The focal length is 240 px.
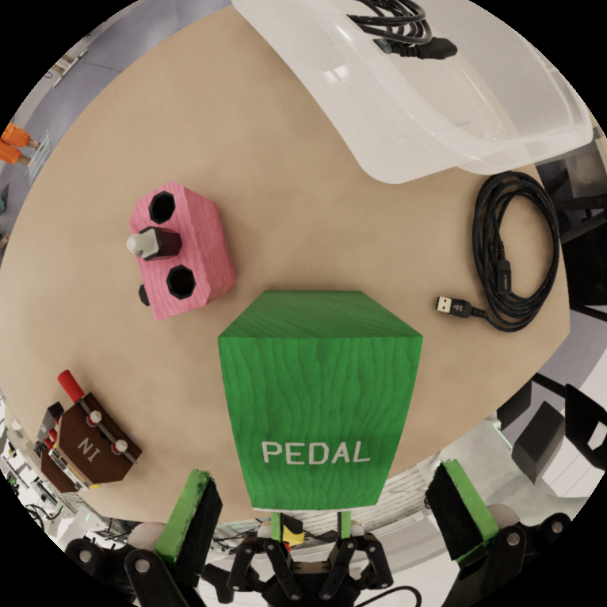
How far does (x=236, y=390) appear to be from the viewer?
3.24 inches

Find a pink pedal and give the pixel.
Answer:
(173,237)

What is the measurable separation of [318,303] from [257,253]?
7.0cm

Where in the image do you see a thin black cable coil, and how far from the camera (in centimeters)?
(502,283), 16.2 centimeters

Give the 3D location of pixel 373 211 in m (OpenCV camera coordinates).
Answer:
(0.053, -0.069, 0.165)

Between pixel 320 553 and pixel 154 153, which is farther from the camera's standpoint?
pixel 320 553

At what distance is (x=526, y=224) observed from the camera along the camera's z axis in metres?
0.162

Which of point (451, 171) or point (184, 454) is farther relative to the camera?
point (184, 454)

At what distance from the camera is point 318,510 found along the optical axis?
101 millimetres

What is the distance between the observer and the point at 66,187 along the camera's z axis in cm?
15.2

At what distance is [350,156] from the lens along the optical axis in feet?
0.511

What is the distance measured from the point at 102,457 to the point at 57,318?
17.9 cm

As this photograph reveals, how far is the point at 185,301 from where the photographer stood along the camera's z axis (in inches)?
4.89

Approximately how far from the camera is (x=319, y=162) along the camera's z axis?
15.7cm

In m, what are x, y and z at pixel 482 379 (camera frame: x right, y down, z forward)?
(0.193, 0.082, 0.197)

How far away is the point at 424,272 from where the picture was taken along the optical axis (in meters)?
0.174

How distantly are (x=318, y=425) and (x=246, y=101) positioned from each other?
229mm

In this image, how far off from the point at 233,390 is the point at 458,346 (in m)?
0.202

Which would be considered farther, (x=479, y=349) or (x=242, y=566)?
(x=479, y=349)
